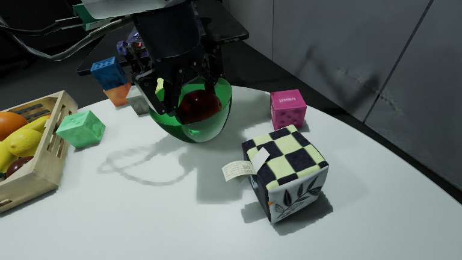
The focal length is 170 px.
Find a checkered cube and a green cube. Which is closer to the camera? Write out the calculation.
Checkered cube: pixel (293, 179), depth ≈ 18.4 cm
Green cube: pixel (79, 136), depth ≈ 36.7 cm
Depths: 18.4 < 36.7
Closer to the camera: checkered cube
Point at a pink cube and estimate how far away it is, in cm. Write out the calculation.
Pixel: (292, 107)
Edge pixels: (270, 111), (306, 107)
Span in the image = √((306 − 270)² + (111 − 107)²) = 36 px
Actual span ≈ 6.9 cm
Depth = focal length × actual span ÷ span in the image = 170 × 6.9 ÷ 36 = 32.6 cm
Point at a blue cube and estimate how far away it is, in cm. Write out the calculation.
Pixel: (110, 74)
Edge pixels: (103, 60), (113, 88)
Span in the image = √((113 − 103)² + (88 − 60)²) = 30 px
Actual span ≈ 7.4 cm
Depth = focal length × actual span ÷ span in the image = 170 × 7.4 ÷ 30 = 41.9 cm
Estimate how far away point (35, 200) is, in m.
0.308
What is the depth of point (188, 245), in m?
0.226
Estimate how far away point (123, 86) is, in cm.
44.9
